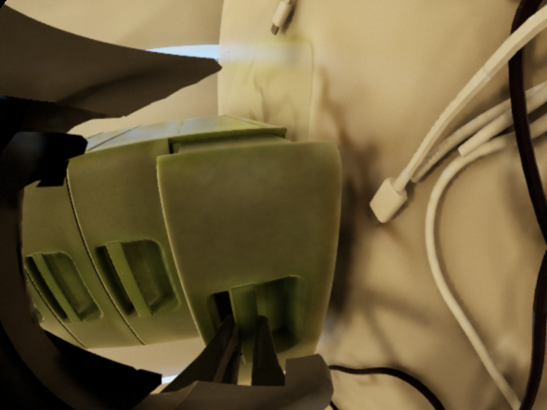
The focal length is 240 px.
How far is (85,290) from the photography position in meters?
0.122

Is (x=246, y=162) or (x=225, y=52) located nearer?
(x=246, y=162)

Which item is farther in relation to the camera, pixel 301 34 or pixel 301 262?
pixel 301 34

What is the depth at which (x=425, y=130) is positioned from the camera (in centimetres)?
6.6

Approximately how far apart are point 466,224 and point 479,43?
2.26 inches

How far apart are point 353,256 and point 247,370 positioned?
0.092 meters

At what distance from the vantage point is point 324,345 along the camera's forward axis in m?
0.162

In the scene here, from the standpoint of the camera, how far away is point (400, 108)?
7.4cm

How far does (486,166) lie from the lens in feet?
0.158

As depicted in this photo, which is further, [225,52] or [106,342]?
[225,52]

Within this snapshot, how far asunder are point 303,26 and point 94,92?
0.474 ft

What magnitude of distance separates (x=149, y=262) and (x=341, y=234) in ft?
0.387

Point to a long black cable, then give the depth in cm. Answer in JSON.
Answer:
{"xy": [521, 127], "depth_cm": 2.8}

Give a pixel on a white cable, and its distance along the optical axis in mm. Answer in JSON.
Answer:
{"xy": [393, 192], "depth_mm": 76}

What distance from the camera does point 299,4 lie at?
11.0 centimetres

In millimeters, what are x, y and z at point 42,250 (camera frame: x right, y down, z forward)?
(-139, 27, 90)

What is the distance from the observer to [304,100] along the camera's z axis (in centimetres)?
13.3

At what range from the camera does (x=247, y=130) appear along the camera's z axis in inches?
4.89

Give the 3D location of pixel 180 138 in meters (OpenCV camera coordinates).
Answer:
(-0.049, -0.035, 0.113)
